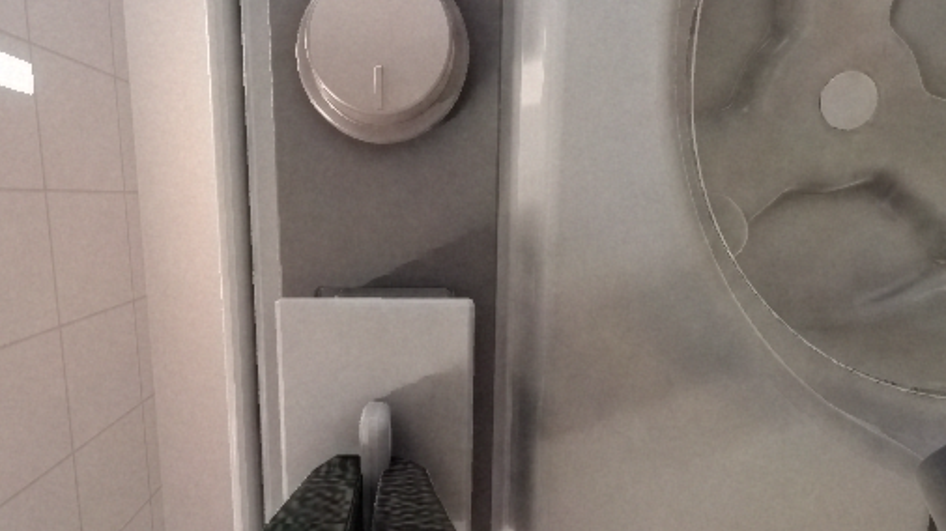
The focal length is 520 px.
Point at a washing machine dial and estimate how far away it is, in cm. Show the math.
Pixel: (358, 64)
Edge pixels: (297, 52), (469, 52)
Size in the image = 469 - 297 = 172 px
Actual size ≈ 4.9 cm
Depth = focal length * actual size / size in the image = 520 * 4.9 / 172 = 14.8 cm
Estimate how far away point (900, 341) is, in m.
0.237
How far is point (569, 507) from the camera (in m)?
0.157
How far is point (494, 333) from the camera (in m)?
0.165
